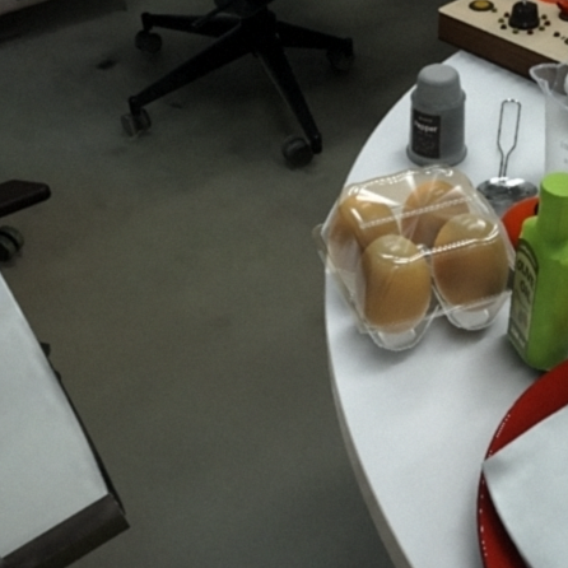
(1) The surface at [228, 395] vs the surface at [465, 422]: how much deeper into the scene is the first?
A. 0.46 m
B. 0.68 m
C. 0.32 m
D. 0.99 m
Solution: D
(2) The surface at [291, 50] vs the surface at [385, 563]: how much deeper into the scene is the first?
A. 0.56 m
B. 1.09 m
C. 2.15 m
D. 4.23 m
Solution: B
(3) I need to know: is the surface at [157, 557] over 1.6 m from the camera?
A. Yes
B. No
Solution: B
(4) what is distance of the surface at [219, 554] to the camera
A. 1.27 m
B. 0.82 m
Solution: A
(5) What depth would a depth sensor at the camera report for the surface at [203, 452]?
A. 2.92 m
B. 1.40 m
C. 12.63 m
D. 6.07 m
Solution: B
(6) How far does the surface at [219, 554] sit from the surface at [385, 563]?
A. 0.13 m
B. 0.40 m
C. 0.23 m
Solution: C
